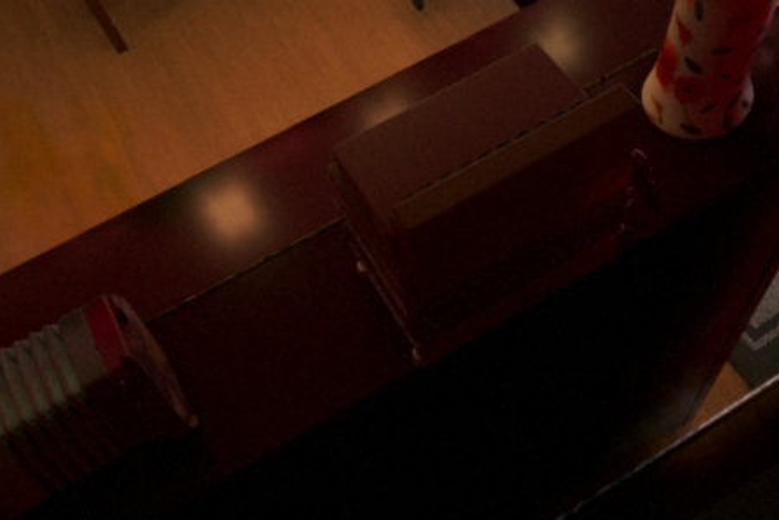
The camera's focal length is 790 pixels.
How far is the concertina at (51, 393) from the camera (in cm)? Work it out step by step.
True size ≈ 14.6 cm
Opposite edges: (25, 340), (90, 472)
Size in the image = √((90 − 25)² + (472 − 340)²) = 147 px
Depth = focal length × true size / size in the image = 790 × 14.6 / 147 = 78.5 cm
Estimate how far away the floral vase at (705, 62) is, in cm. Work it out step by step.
True size ≈ 10.5 cm
Opposite edges: (661, 51), (749, 74)
Size in the image = √((749 − 661)² + (74 − 51)²) = 91 px
Depth = focal length × true size / size in the image = 790 × 10.5 / 91 = 91.2 cm
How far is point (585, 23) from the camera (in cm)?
109.1
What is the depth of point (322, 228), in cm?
97.6
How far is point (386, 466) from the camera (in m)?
1.108
